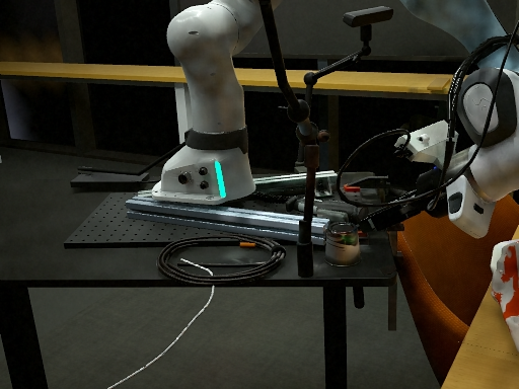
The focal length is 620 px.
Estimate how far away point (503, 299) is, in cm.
94.6
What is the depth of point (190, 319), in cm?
249.1
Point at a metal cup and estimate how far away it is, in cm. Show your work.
Pixel: (343, 252)
Endpoints: (343, 222), (343, 267)
Size in pixels = 267 - 222 = 45 px
True size ~ 8.4 cm
Depth = focal length * true size / size in pixels = 620 * 8.4 / 45 = 115.7 cm
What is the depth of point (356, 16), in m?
1.539
